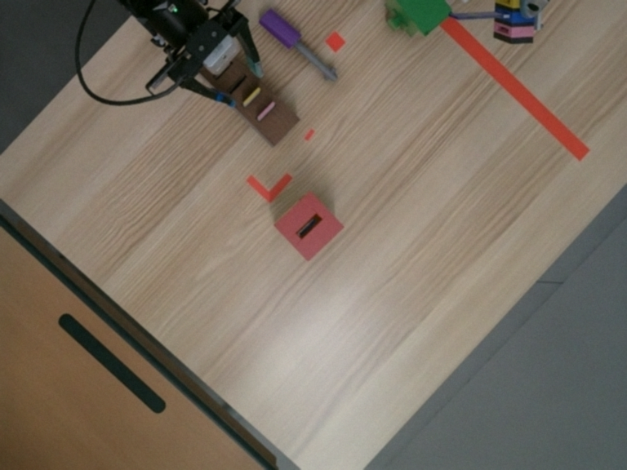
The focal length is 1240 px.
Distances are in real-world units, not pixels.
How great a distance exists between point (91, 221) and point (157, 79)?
0.227m

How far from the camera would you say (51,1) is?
7.463 feet

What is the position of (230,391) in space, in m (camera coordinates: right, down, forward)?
(-0.105, 0.197, 1.562)

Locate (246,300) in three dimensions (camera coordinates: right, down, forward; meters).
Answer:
(-0.084, 0.083, 1.561)

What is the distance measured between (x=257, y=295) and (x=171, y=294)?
0.108 m

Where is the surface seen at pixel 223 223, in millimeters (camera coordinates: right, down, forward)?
(-113, -15, 1557)

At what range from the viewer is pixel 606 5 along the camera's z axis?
62.20 inches

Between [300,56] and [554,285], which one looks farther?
[554,285]

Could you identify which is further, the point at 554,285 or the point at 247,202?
the point at 554,285

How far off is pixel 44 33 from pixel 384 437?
43.60 inches

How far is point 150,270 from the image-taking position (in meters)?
1.552

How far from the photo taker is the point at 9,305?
1534 millimetres

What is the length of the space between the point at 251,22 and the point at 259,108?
12.4cm

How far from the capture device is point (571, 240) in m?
1.585

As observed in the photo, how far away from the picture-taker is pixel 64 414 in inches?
60.68

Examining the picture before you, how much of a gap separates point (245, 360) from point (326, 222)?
0.221 meters

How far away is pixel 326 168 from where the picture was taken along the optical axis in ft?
5.127

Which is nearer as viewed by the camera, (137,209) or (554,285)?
(137,209)

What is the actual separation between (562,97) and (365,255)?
0.323 m

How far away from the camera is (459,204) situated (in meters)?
1.574

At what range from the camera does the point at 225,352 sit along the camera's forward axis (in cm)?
156.1
